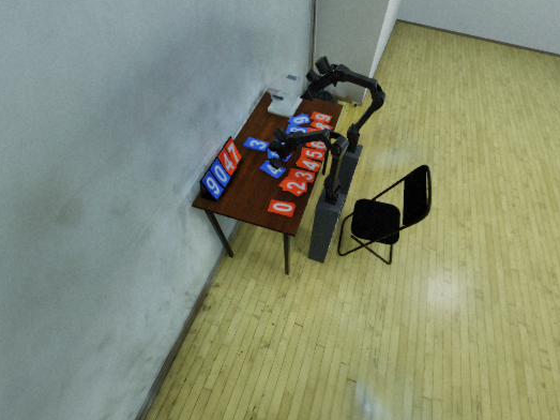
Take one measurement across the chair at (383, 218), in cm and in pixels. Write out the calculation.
Real size ~ 69.0 cm
Opposite edges: (361, 248), (424, 165)
Size in pixels = sqrt((424 - 361)**2 + (248 - 165)**2) = 104 px
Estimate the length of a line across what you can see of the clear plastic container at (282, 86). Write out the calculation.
Real size ~ 25.6 cm
Opposite edges: (276, 107), (288, 72)
Size in pixels = sqrt((288 - 276)**2 + (107 - 72)**2) = 37 px
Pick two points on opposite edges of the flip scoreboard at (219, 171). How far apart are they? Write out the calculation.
Real size ~ 37.1 cm
Opposite edges: (203, 198), (236, 145)
Size in pixels = sqrt((236 - 203)**2 + (198 - 145)**2) = 62 px
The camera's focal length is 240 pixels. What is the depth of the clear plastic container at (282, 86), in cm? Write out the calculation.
Depth = focal length * real size / size in pixels = 240 * 25.6 / 37 = 166.1 cm
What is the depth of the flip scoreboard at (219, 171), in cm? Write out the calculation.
Depth = focal length * real size / size in pixels = 240 * 37.1 / 62 = 143.6 cm
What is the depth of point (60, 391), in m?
0.906
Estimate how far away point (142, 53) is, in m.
0.859
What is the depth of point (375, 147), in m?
2.741
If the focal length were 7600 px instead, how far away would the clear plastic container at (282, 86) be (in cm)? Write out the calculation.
Depth = focal length * real size / size in pixels = 7600 * 25.6 / 37 = 5258.4 cm
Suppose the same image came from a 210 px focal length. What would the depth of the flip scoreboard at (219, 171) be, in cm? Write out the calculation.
Depth = focal length * real size / size in pixels = 210 * 37.1 / 62 = 125.7 cm
